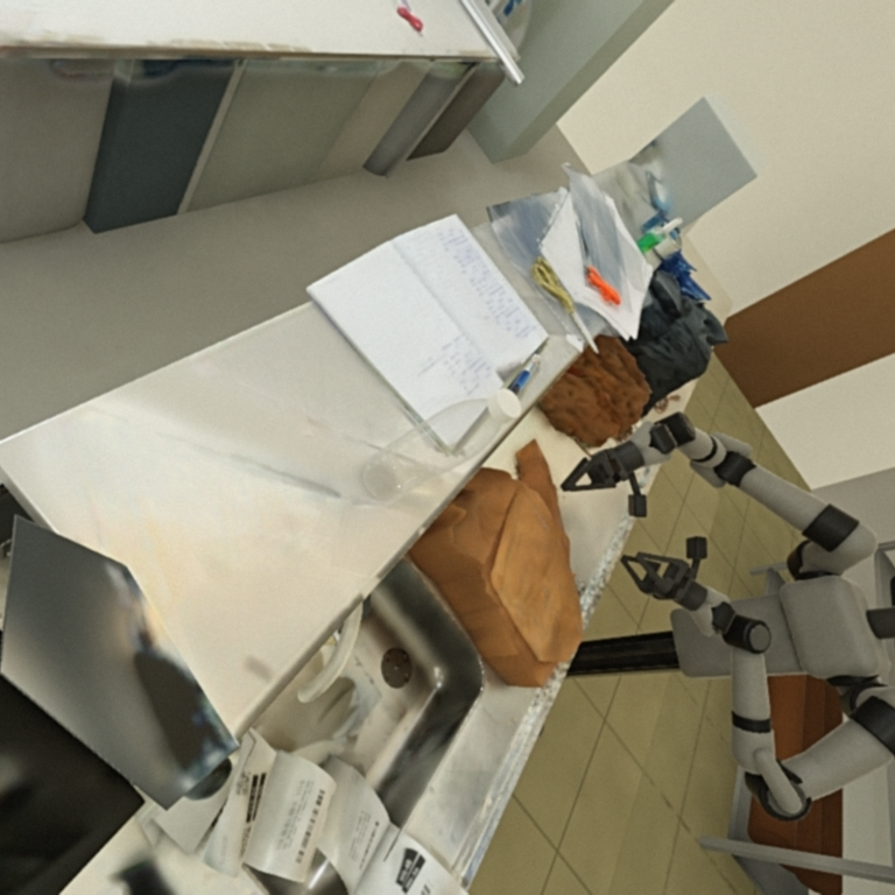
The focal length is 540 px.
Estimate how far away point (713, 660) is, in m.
1.303
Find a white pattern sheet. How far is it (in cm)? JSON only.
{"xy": [562, 230], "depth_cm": 121.6}
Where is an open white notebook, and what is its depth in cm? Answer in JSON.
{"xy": [448, 296], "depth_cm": 86.5}
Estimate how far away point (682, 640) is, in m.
1.376
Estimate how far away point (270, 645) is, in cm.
50.9
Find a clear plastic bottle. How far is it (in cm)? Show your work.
Location: (422, 459)
Opposite edges: (417, 425), (445, 473)
Size in the image = sqrt((445 - 417)**2 + (473 - 425)**2) = 56 px
True size ~ 5.9 cm
Distance = focal length * true size / size in the image = 540 * 5.9 / 56 = 56.9 cm
